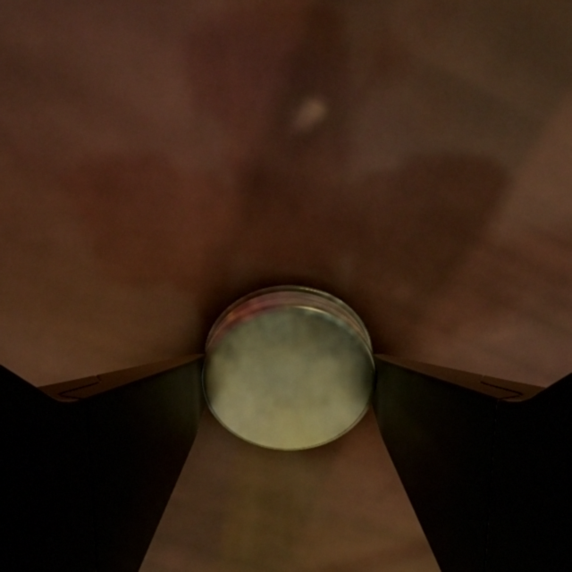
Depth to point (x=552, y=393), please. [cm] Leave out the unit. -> 3.8
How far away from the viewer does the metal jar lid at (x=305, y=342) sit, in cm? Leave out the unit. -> 8.4
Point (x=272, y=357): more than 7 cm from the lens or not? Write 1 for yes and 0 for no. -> 1
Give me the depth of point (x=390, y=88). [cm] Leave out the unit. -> 7.8
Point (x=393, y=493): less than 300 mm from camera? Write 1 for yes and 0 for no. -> 1
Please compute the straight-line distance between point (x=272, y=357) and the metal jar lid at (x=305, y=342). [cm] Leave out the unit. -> 0.9
